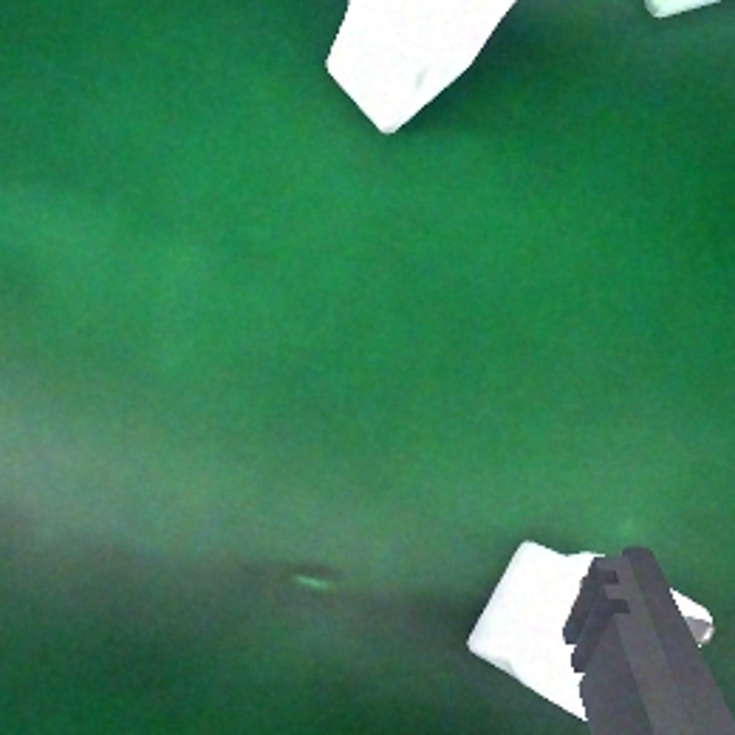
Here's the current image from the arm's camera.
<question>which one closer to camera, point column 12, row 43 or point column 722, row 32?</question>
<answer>Point column 12, row 43</answer>
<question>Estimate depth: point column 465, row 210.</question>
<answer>305mm</answer>
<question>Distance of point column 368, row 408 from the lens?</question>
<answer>290mm</answer>
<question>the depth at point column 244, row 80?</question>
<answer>295mm</answer>
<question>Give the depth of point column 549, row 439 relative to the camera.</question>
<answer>301mm</answer>
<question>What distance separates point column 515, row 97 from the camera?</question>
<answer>314mm</answer>
